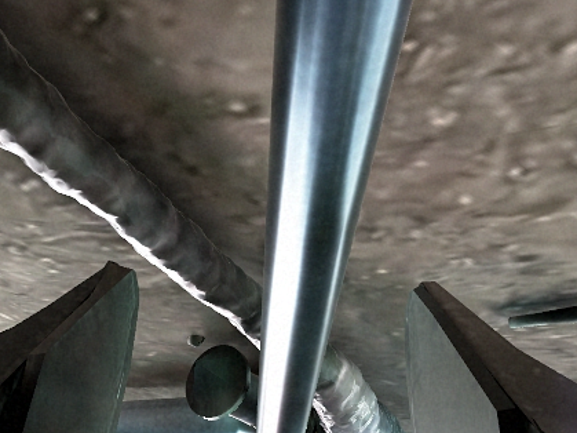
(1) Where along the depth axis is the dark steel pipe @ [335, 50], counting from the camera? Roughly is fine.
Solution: 0.10m
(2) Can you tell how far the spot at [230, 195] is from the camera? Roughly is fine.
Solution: 0.20m
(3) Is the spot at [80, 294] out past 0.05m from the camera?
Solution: yes
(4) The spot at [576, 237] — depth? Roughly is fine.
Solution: 0.19m
